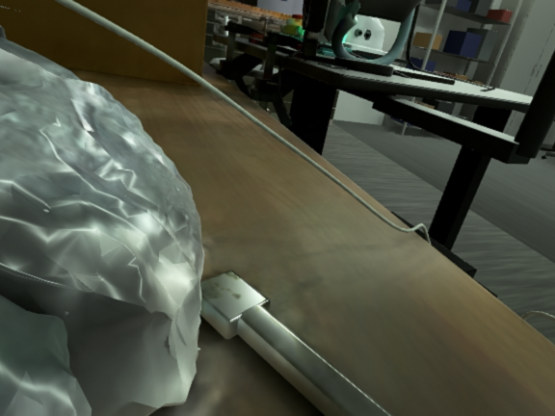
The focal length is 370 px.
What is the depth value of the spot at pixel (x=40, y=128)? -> The spot at pixel (x=40, y=128) sits about 11.8 cm away.
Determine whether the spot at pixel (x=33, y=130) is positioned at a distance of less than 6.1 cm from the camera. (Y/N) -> N.
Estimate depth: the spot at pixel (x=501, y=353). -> 18.4 cm, roughly.
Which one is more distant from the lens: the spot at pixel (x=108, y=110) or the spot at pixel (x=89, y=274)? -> The spot at pixel (x=108, y=110) is farther.
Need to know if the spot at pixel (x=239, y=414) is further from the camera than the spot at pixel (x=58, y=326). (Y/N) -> Y.
